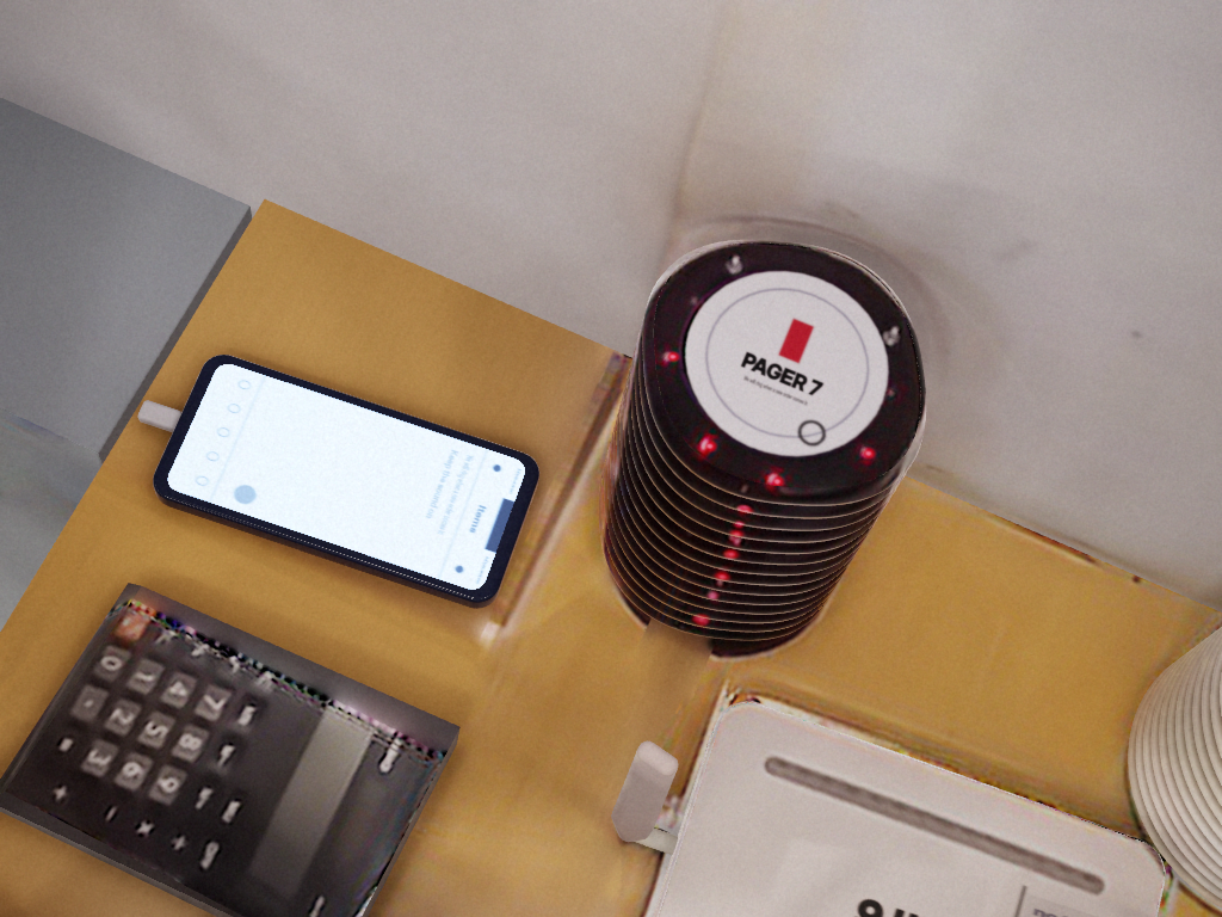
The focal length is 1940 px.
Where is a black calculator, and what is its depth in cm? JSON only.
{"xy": [196, 755], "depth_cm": 76.3}
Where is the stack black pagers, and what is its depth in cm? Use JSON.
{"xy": [839, 352], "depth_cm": 68.2}
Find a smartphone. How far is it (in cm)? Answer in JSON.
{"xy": [364, 461], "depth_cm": 83.6}
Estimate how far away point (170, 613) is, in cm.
78.7
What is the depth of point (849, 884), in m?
0.766
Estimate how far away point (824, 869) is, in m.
0.767
